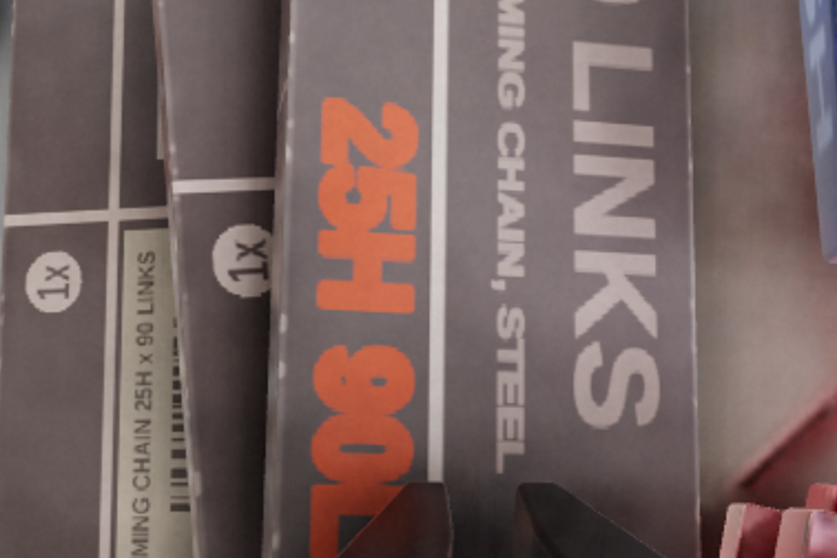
sideways offset point <120, 486> vs gripper
Use inches. Return JSON. Count left as positive. -> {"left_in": 1.8}
How much reach is still needed along the approach axis to get level with point <145, 220>, in inches? Return JSON. -> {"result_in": 1.8}
How far does the TCP still need to travel forward to reach the level of point <120, 486>, in inches? Return JSON. -> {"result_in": 1.1}
In image terms, is point <145, 220> left of the end effector? Return JSON. -> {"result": true}
